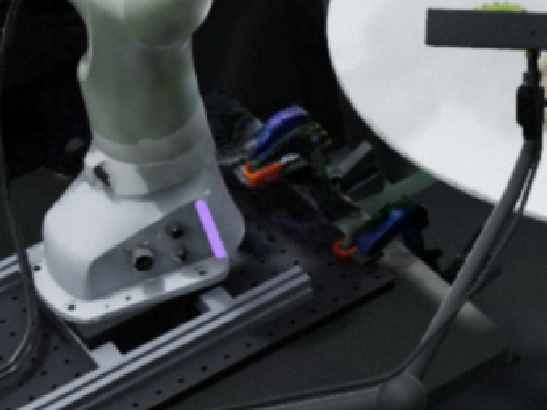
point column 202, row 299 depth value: 1.83 meters
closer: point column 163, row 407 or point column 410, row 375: point column 410, row 375
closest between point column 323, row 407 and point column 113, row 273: point column 323, row 407
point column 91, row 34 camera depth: 1.66 meters
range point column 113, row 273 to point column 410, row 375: 0.54 meters
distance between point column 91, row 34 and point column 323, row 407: 0.49 meters
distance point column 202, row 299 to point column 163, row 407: 0.12 meters
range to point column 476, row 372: 1.75 meters
